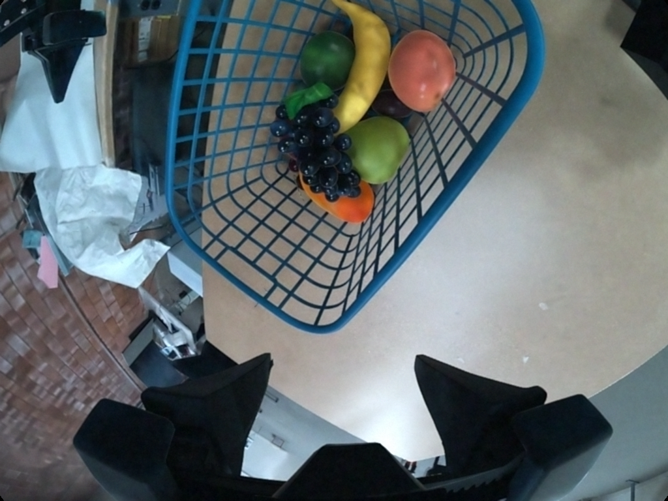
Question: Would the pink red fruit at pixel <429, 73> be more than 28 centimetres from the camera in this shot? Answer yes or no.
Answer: no

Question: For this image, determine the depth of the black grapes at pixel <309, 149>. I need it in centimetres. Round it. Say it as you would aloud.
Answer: twenty-five centimetres

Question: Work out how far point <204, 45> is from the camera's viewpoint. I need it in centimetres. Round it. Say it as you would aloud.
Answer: one hundred thirty centimetres

